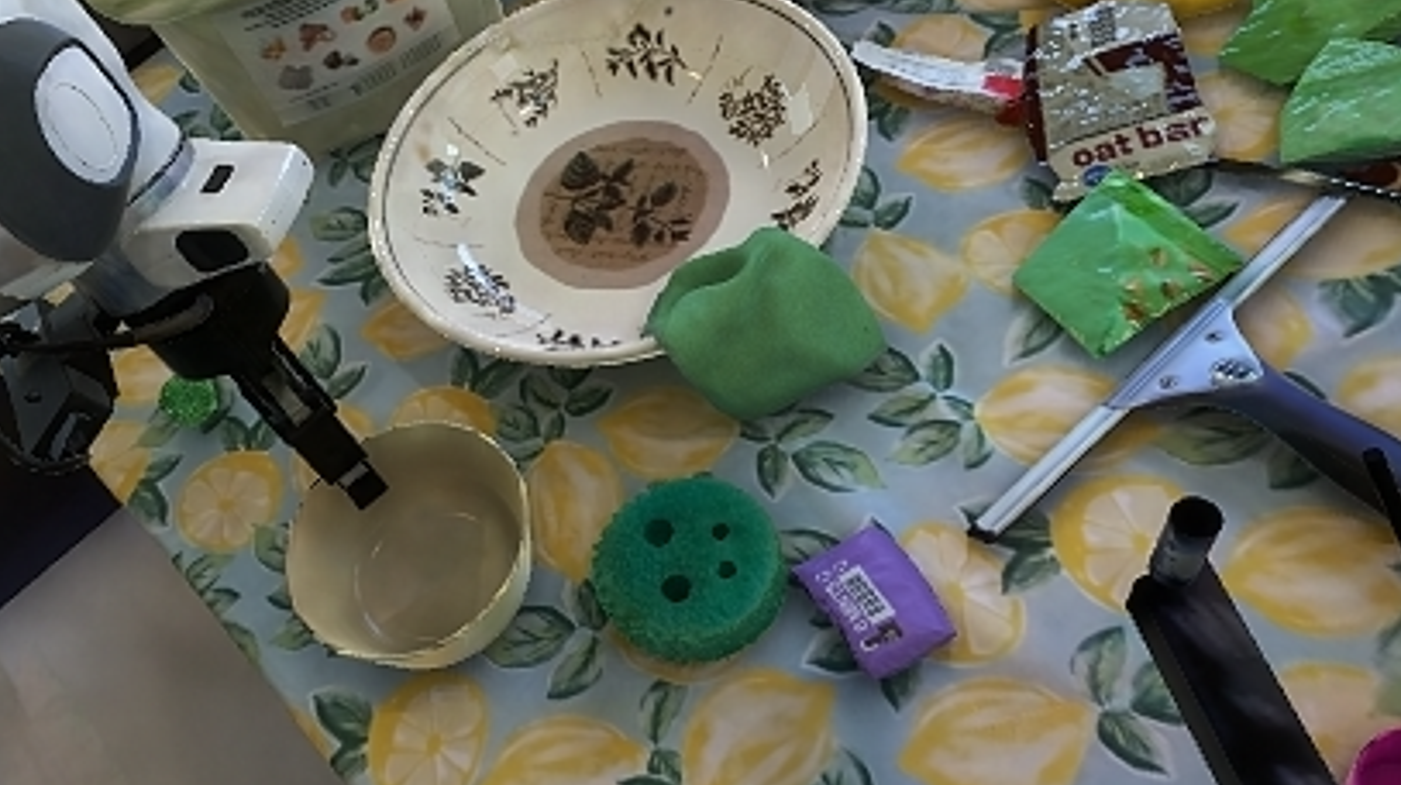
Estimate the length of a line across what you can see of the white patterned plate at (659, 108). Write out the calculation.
Physical size ≈ 32.9 cm
Edge pixels: (407, 306), (818, 22)
Size in the image = √((818 − 407)² + (306 − 22)²) = 500 px
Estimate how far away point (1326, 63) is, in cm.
66.7
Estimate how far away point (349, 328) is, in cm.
79.6
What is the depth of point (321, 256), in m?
0.841
